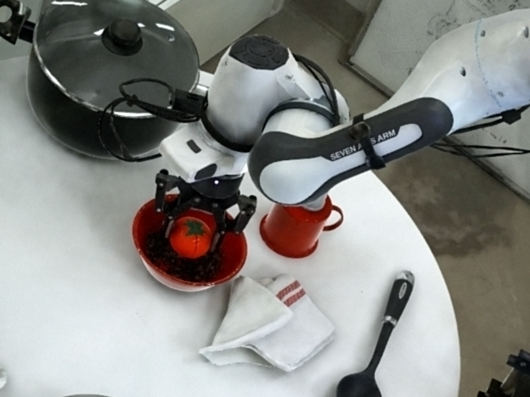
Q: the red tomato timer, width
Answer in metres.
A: ~0.06 metres
